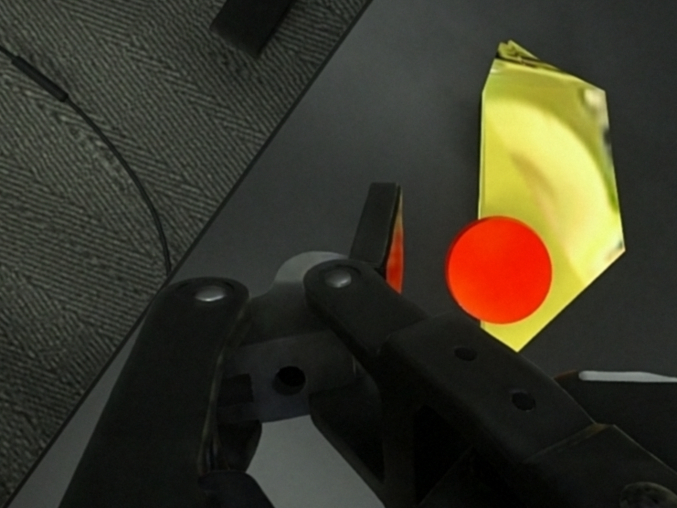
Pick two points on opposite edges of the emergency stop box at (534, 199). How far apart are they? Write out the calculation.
Real size ≈ 5.1 cm
Endpoints: (478, 188), (620, 217)
Size in pixels = √((620 − 478)² + (217 − 188)²) = 145 px
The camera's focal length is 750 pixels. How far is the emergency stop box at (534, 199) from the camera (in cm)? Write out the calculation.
Distance = focal length × real size ÷ size in pixels = 750 × 5.1 ÷ 145 = 26.4 cm
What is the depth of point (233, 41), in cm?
96.7
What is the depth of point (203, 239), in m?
0.303
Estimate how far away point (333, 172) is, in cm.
30.4
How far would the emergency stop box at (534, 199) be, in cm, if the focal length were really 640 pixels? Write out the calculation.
Distance = focal length × real size ÷ size in pixels = 640 × 5.1 ÷ 145 = 22.5 cm
